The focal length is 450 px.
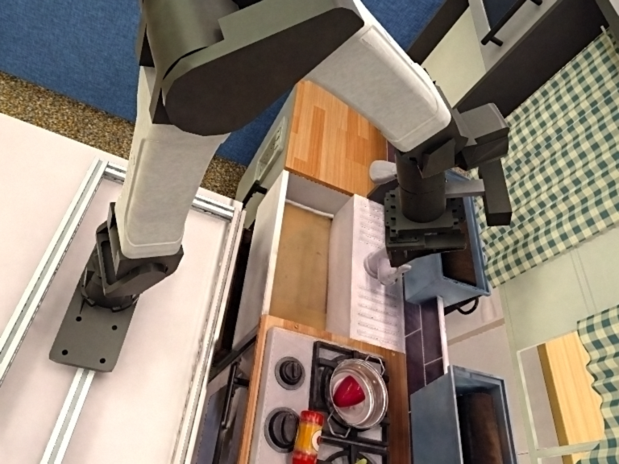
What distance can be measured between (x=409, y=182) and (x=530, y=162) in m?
0.26

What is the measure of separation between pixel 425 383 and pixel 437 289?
15.1 cm

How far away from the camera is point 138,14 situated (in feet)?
3.65

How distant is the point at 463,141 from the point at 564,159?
9.88 inches

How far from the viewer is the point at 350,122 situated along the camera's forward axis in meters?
1.07

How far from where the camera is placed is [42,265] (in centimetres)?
54.2

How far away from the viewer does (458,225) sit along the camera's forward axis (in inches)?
22.08

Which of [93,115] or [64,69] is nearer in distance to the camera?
[64,69]

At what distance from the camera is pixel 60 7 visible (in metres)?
1.11

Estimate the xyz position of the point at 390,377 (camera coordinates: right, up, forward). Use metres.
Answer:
(0.137, -0.246, 0.760)

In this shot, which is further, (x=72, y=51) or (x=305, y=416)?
(x=72, y=51)

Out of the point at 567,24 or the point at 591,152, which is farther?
the point at 567,24

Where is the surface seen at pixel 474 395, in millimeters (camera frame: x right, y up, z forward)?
(232, -230, 633)

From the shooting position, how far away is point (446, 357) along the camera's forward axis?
71.0 centimetres

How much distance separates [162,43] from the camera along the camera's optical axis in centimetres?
25.8

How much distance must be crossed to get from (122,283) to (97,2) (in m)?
0.94

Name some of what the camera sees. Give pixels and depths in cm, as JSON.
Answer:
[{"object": "red toy vegetable", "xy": [350, 386], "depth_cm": 63.7}, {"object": "stove knob", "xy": [293, 372], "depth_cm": 64.7}, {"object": "silver pot", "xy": [374, 403], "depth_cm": 67.7}]

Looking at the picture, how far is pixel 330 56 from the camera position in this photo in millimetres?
284
